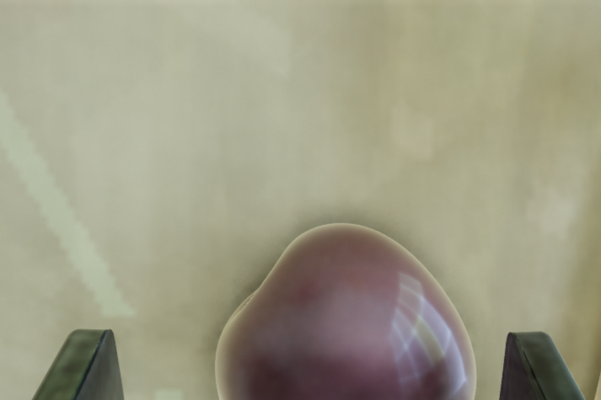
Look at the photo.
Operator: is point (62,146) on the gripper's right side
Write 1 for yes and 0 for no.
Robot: 0
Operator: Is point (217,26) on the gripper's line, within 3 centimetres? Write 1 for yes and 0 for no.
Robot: 0
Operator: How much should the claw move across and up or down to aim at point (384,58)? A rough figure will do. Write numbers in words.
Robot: two centimetres to the right, five centimetres up
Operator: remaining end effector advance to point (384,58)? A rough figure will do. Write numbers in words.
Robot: four centimetres
